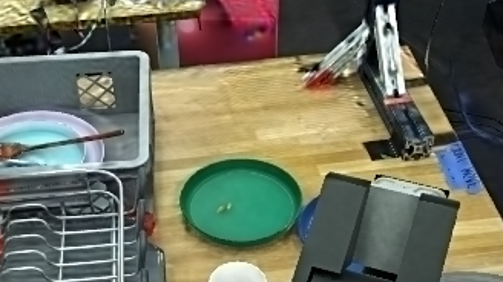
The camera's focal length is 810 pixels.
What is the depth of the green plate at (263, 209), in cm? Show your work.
Real size ≈ 18.5 cm
Edges: (179, 202), (302, 202)
Size in pixels = 302 - 179 = 123 px
Depth = focal length · real size / size in pixels = 810 · 18.5 / 123 = 121.8 cm
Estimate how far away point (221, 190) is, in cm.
126.0
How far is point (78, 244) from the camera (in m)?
1.16
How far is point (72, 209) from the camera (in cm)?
120.3
